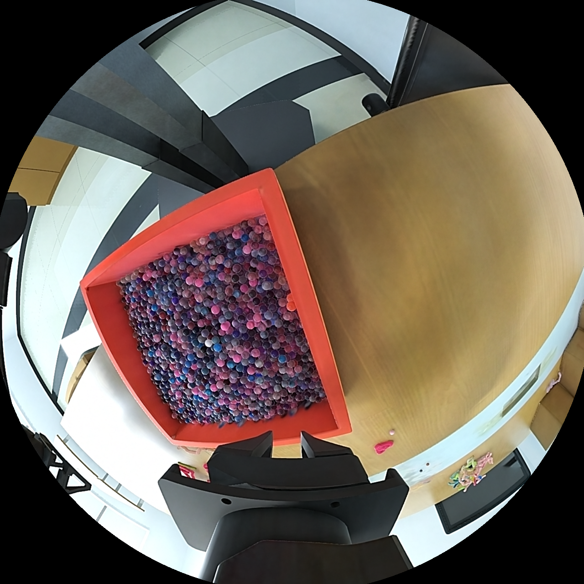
Distance of the pale tabletop strip @ (x=493, y=413) from the lens?
Answer: About 23.4 cm
Would the surface at (x=341, y=207) be more than 40 cm from the camera in this shot? (Y/N)
Answer: N
Give me the depth of the surface at (x=160, y=402).
Answer: About 20.6 cm
I'm wondering how far the surface at (x=400, y=457) is from the pale tabletop strip @ (x=493, y=413).
Answer: About 23.5 cm
